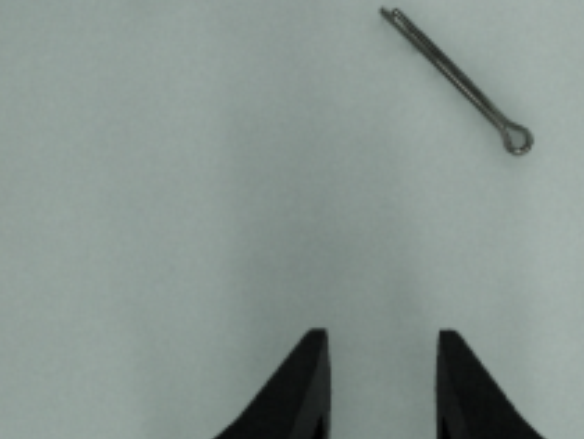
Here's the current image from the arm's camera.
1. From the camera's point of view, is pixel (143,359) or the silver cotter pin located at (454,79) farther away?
The farther one is pixel (143,359).
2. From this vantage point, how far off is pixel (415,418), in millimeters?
163 millimetres from the camera.
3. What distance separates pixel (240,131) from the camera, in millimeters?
I'd estimate 161 millimetres.
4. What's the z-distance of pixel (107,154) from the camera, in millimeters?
The camera is 166 millimetres from pixel (107,154).
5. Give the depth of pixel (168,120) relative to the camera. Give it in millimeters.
163 millimetres or so.
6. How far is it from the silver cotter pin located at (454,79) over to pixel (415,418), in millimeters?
My estimate is 91 millimetres.
